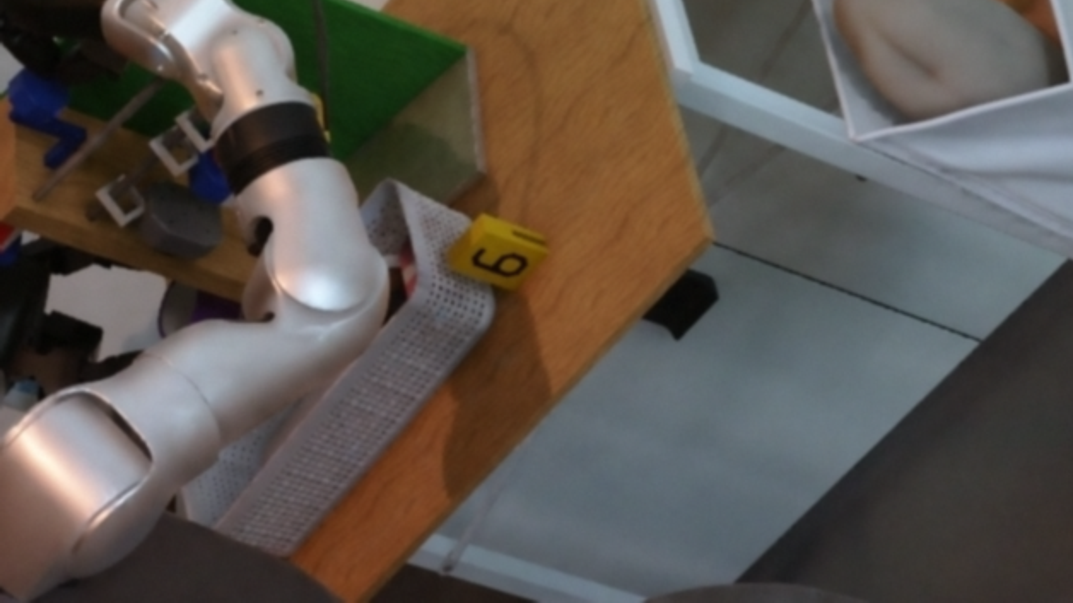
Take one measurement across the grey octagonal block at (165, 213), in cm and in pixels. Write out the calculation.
Real size ≈ 7.5 cm
Edges: (112, 181), (218, 245)
Apparent size = √((218 − 112)² + (245 − 181)²) = 124 px
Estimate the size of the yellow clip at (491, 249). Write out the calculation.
Real size ≈ 4.9 cm
Edges: (458, 238), (536, 266)
Apparent size = √((536 − 458)² + (266 − 238)²) = 83 px
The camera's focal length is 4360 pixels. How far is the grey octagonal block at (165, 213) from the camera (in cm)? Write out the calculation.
Depth = focal length × real size ÷ apparent size = 4360 × 7.5 ÷ 124 = 263.7 cm
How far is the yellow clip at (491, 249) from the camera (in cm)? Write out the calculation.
Depth = focal length × real size ÷ apparent size = 4360 × 4.9 ÷ 83 = 257.4 cm
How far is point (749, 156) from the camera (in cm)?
317.1
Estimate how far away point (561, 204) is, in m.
2.526
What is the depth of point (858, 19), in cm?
258.9
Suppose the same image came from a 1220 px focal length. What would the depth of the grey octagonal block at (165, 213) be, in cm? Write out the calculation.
Depth = focal length × real size ÷ apparent size = 1220 × 7.5 ÷ 124 = 73.8 cm
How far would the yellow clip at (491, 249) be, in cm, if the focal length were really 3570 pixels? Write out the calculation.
Depth = focal length × real size ÷ apparent size = 3570 × 4.9 ÷ 83 = 210.8 cm
